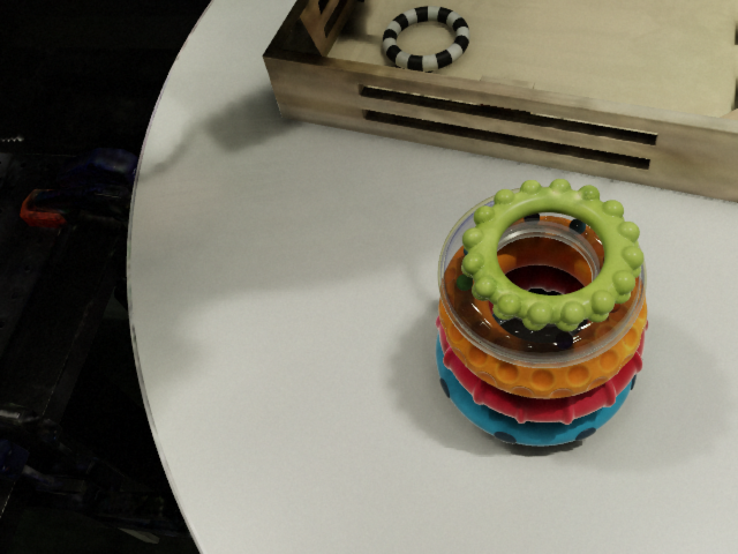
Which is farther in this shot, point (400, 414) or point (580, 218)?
point (400, 414)

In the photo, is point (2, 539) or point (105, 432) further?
point (105, 432)

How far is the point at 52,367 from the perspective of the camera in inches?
21.18

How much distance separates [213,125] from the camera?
1.641ft

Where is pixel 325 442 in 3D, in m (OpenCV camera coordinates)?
(-0.022, 0.084, 0.367)

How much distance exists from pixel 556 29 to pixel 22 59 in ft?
1.75

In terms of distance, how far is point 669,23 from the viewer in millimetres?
490

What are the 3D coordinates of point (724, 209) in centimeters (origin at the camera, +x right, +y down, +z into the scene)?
(20.0, -3.8, 40.9)

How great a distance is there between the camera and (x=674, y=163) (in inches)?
15.84

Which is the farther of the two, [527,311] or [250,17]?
[250,17]

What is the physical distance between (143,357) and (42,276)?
0.703 feet

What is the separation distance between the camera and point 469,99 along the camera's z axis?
418mm

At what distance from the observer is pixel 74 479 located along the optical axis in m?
0.51

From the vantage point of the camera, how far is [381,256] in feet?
1.39

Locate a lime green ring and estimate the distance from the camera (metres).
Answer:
(479, 249), 0.285 metres

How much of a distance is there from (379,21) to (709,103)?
232 millimetres

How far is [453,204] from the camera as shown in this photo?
436 mm

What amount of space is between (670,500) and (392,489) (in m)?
0.13
